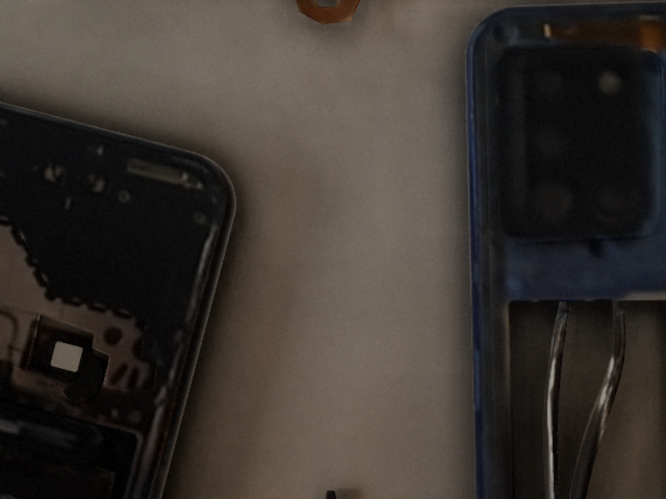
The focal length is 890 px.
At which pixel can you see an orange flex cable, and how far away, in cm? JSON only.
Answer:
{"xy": [341, 16], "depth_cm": 14.9}

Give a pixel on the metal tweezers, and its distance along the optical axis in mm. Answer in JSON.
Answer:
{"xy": [596, 432], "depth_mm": 152}

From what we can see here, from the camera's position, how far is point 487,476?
0.152m

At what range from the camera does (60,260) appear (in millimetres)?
151

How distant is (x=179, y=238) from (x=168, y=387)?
25 millimetres

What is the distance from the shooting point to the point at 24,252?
0.495ft

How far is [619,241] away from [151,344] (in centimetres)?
8.1

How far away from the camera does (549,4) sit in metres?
0.153

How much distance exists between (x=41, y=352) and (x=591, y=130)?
0.101 m

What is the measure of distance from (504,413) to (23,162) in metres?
0.092

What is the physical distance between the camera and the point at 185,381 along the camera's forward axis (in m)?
0.152

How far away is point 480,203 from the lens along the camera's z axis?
0.152 metres

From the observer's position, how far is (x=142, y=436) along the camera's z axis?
5.96 inches

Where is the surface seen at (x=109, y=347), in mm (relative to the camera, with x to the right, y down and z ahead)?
(-38, 17, 151)

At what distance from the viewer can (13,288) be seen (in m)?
0.151

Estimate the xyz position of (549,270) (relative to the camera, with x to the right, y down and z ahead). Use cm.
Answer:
(3.7, 0.4, 15.1)
